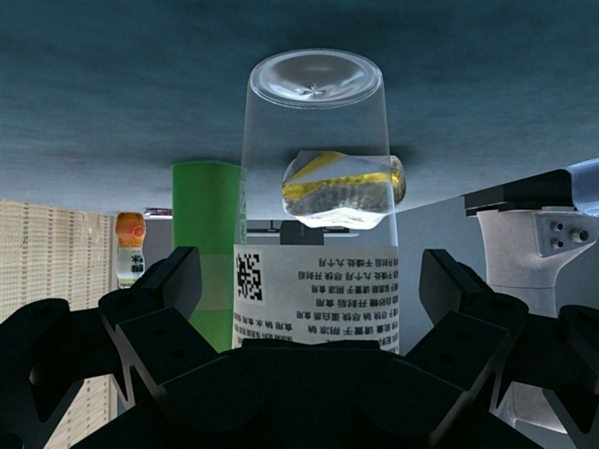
Taking depth into account, the clear bottle at <331, 161> and the orange drink bottle at <135, 227> are 33.5 inches apart.
The distance from the camera to the orange drink bottle at <135, 227> comes out to 34.6 inches.
The photo places the clear bottle at <331, 161> at a depth of 4.9 inches.
In this photo, of point <102, 396> and point <229, 283>, the more distant one is point <102, 396>.
